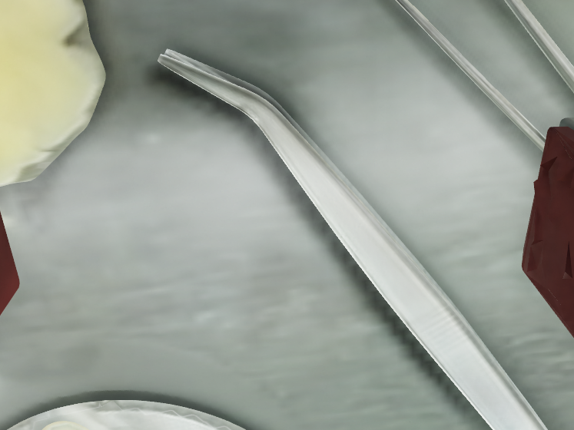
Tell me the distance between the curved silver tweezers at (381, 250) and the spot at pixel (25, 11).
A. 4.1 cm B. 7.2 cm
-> B
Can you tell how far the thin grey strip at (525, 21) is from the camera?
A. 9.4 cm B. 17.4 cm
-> A
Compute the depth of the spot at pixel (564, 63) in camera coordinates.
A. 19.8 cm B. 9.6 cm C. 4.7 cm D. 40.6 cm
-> B
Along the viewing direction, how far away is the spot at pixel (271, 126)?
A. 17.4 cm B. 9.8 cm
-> B
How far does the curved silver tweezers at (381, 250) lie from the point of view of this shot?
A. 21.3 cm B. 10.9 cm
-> B
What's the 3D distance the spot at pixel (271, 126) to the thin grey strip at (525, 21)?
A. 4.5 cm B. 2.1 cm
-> A
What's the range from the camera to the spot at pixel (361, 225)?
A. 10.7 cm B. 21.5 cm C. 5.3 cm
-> A
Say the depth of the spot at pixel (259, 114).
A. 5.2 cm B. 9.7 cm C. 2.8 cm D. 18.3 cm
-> B
